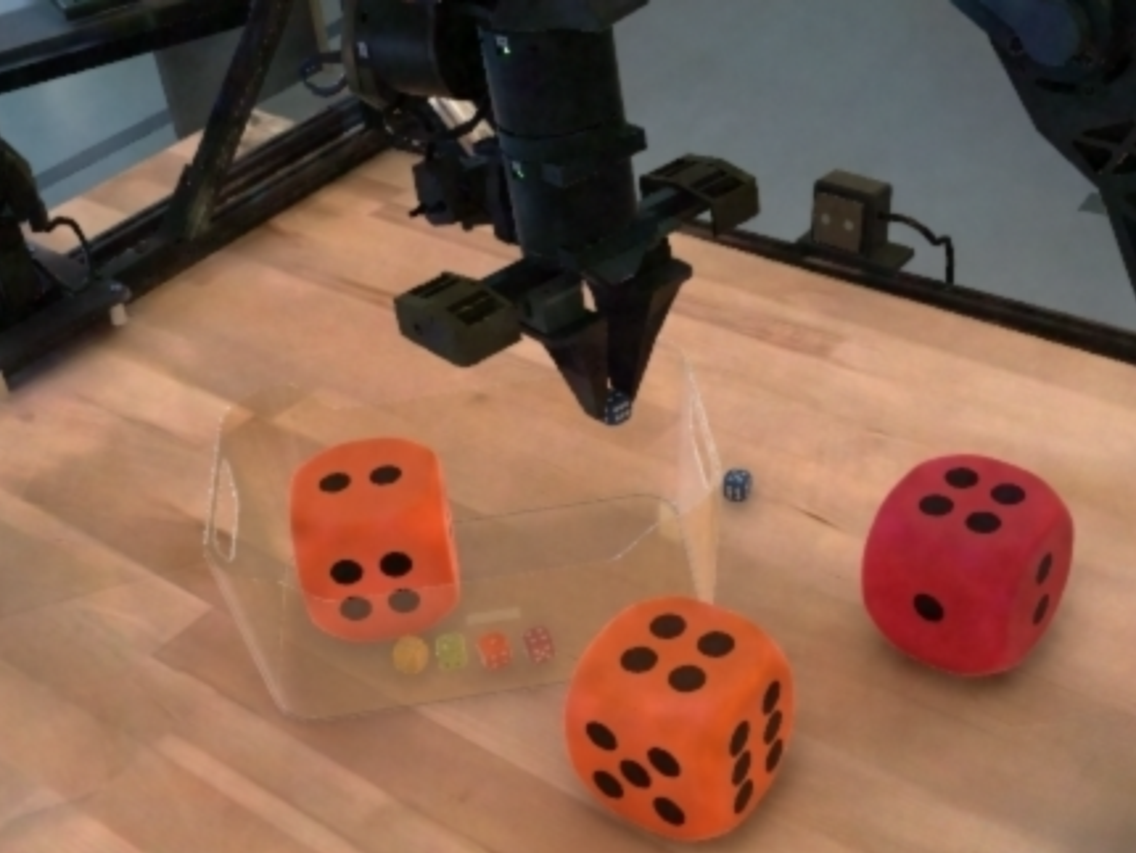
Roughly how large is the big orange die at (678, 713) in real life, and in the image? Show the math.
Physical size ≈ 10.7 cm
Edges: (626, 818), (730, 610)
Apparent size = √((730 − 626)² + (818 − 610)²) = 233 px
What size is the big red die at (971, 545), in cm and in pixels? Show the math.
Physical size ≈ 10.8 cm
Edges: (927, 665), (1003, 462)
Apparent size = √((1003 − 927)² + (665 − 462)²) = 217 px
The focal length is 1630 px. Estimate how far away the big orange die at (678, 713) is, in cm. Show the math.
Depth = focal length × physical size / apparent size = 1630 × 10.7 / 233 = 74.9 cm
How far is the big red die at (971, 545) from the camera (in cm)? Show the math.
Depth = focal length × physical size / apparent size = 1630 × 10.8 / 217 = 81.1 cm
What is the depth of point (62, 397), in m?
1.10
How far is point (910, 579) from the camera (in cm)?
79.3
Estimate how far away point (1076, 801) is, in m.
0.75
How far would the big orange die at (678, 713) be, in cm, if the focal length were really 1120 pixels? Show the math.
Depth = focal length × physical size / apparent size = 1120 × 10.7 / 233 = 51.4 cm
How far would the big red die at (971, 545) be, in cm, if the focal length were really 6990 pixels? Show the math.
Depth = focal length × physical size / apparent size = 6990 × 10.8 / 217 = 347.9 cm
